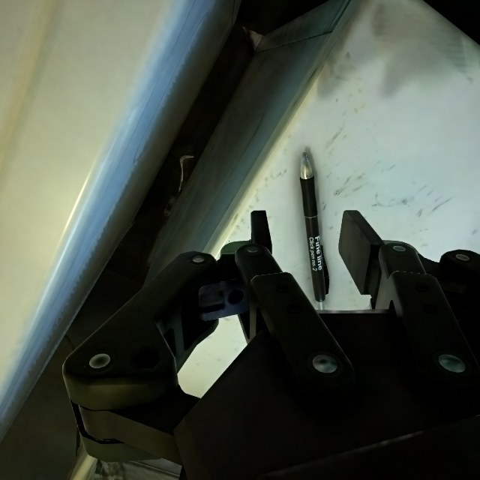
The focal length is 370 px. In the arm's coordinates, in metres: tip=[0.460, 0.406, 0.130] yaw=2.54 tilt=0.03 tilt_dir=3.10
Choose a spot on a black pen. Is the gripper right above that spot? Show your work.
Black pen: pixel (320, 276)
Going straight down, the gripper lands at: (272, 161)
Gap right in the picture ≈ 0.044 m
Gap up in the picture ≈ -0.098 m
Picture right, in the arm's axes = (cos(yaw), sin(yaw)) = (cos(2.54), sin(2.54)) = (-0.824, 0.566)
Picture up, in the arm's axes = (-sin(yaw), cos(yaw)) = (-0.566, -0.824)
Move = gap right * picture right + gap up * picture up = 0.044 * (-0.824, 0.566) + (-0.098) * (-0.566, -0.824) = (0.019, 0.106) m
New position = tip + move = (0.460, 0.406) + (0.019, 0.106) = (0.479, 0.512) m
Distance to move = sqrt(0.019^2 + 0.106^2) = 0.108 m
Lined up (within 0.02 m)? 0.108 >= 0.02, so no
